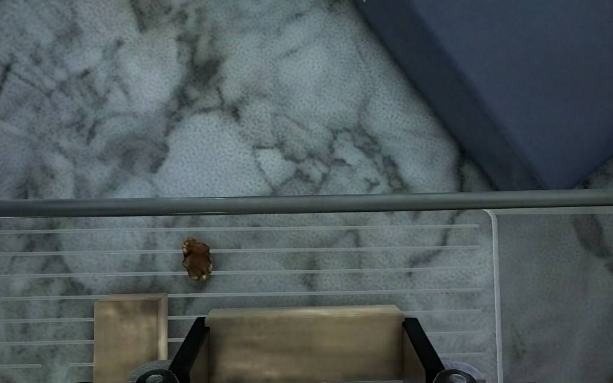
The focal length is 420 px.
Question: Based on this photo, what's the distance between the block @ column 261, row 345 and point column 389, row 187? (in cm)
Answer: My estimate is 8.9 cm.

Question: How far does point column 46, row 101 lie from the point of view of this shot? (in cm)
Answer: Estimated at 18.6 cm.

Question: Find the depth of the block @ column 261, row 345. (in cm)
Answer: Maybe 15.5 cm.

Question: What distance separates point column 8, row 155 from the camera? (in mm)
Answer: I'd estimate 184 mm.

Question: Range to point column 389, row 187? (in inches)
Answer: Depth: 7.5 in.

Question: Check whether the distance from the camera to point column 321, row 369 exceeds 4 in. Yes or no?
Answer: Yes

